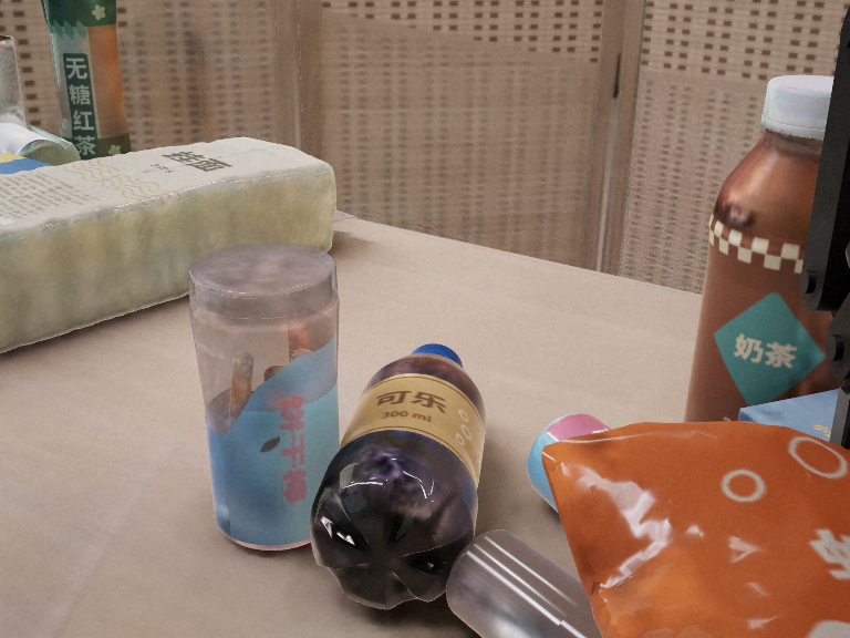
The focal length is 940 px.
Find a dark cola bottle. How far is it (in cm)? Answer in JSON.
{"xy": [384, 531], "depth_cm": 32.3}
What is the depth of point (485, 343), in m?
0.56
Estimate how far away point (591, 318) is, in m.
0.60
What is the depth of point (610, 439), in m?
0.17
